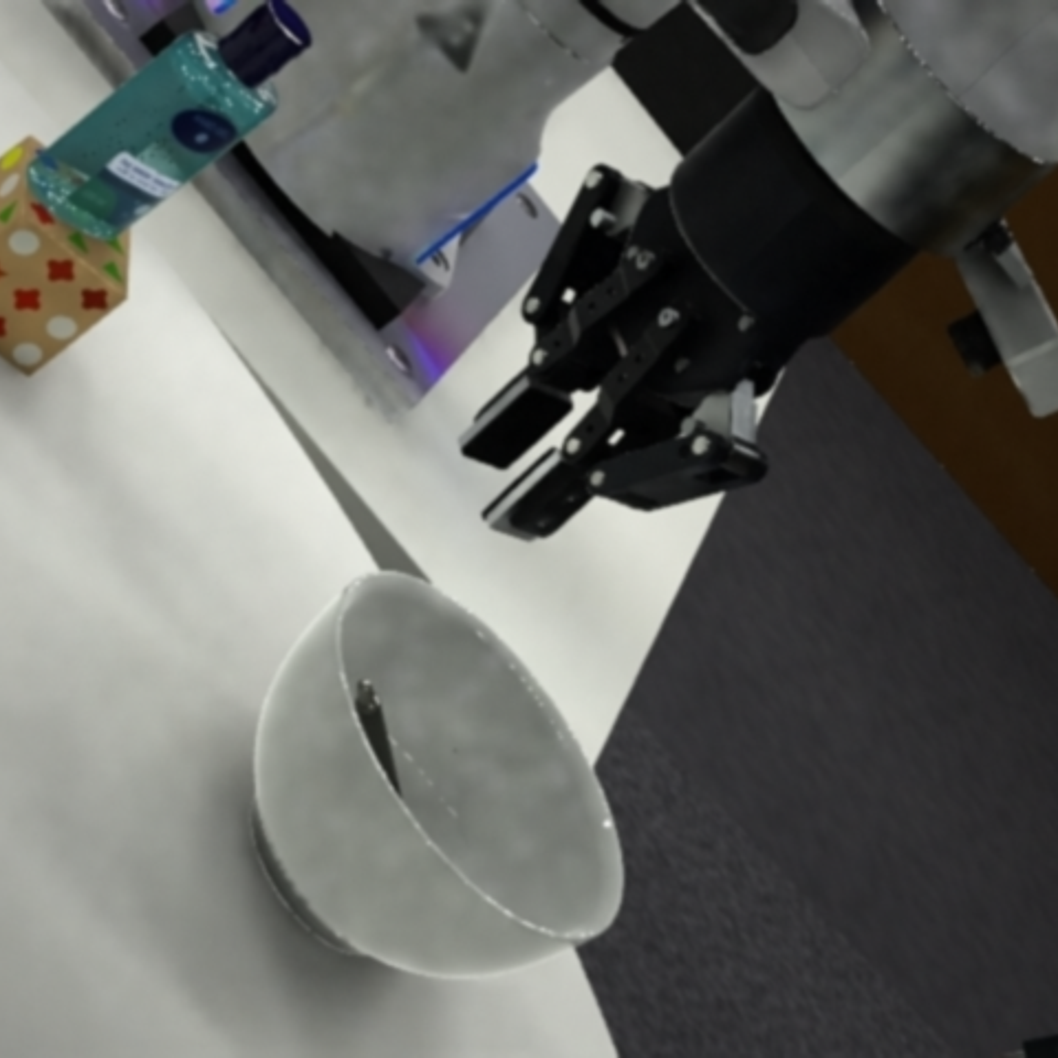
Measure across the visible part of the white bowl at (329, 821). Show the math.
True span: about 14.2 cm
Edge pixels: (282, 661), (570, 949)
Span in the image = sqrt((570 - 282)^2 + (949 - 661)^2) = 407 px
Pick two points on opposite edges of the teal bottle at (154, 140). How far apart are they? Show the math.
True span: about 4.4 cm
Edge pixels: (114, 92), (187, 180)
Span in the image = sqrt((187 - 114)^2 + (180 - 92)^2) = 114 px
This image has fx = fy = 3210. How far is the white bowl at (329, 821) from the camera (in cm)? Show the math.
Depth = focal length * true span / span in the image = 3210 * 14.2 / 407 = 112.0 cm
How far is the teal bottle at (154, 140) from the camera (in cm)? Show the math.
Depth = focal length * true span / span in the image = 3210 * 4.4 / 114 = 123.9 cm
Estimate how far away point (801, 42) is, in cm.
97.4
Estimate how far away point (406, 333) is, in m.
1.498
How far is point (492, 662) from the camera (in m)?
1.211
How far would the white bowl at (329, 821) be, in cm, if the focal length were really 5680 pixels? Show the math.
Depth = focal length * true span / span in the image = 5680 * 14.2 / 407 = 198.2 cm
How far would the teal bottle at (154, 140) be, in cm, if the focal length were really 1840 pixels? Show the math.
Depth = focal length * true span / span in the image = 1840 * 4.4 / 114 = 71.0 cm
